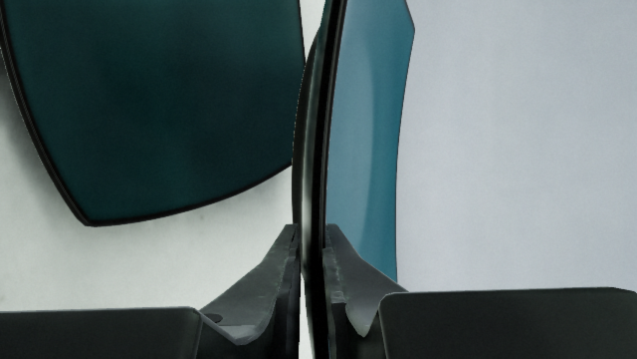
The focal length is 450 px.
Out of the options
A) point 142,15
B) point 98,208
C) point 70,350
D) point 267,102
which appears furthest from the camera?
point 267,102

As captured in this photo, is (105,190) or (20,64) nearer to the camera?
(20,64)

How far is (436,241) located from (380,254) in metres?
0.239

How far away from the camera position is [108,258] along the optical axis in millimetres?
236

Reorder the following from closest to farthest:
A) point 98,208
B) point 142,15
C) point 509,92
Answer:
point 98,208
point 142,15
point 509,92

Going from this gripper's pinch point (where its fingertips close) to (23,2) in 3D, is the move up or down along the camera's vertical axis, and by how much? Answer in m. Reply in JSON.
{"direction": "up", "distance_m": 0.084}

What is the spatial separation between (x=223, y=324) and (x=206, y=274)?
23.1 cm

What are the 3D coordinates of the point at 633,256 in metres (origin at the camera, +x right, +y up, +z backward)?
(0.271, -0.066, -0.384)

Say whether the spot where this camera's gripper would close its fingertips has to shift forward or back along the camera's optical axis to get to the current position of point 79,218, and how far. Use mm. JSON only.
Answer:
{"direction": "forward", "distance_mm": 53}

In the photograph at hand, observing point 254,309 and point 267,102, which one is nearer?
point 254,309

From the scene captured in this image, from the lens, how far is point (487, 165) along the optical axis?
436mm

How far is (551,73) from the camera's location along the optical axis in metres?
0.382

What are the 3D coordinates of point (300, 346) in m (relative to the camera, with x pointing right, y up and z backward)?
(-0.016, -0.142, -0.381)

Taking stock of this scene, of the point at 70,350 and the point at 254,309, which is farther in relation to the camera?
the point at 254,309

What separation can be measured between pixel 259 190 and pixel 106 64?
0.139m

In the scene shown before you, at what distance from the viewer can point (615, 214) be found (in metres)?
0.383

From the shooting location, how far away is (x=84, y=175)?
20.2cm

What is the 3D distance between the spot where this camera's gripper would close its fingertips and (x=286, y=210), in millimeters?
209

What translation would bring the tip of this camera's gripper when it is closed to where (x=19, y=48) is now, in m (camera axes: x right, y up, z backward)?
(-0.117, 0.065, -0.034)

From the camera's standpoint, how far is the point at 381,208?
27.8cm

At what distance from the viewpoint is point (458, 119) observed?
17.31 inches

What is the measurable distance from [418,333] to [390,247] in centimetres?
25.8

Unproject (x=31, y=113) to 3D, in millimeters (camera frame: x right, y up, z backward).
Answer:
(-117, 27, -182)

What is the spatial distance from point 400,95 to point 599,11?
0.647 feet

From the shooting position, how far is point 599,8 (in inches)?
13.79

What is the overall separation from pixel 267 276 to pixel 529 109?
1.218ft

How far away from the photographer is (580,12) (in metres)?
0.358
